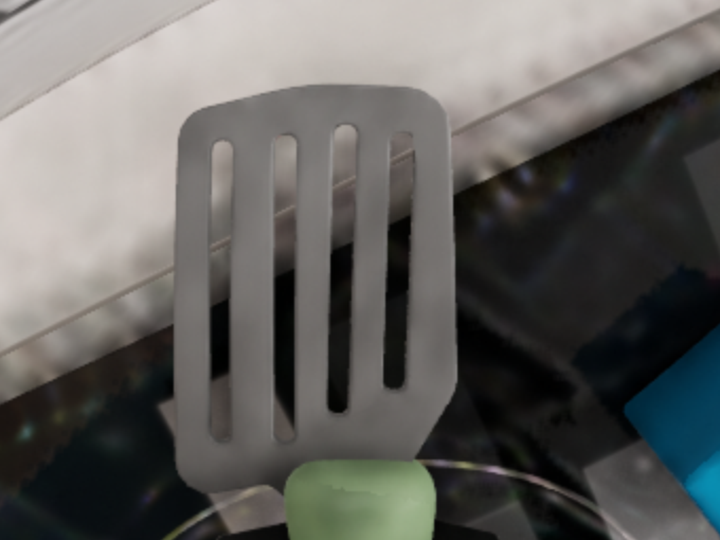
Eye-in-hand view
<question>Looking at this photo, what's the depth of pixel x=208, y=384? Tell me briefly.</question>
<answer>Around 3.4in.</answer>
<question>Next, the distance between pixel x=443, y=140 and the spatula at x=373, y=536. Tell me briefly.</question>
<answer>Straight line: 1.7in.</answer>
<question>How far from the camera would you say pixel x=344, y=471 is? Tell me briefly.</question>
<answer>Roughly 3.3in.</answer>
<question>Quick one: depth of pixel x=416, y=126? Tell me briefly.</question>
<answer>Somewhere near 3.2in.</answer>
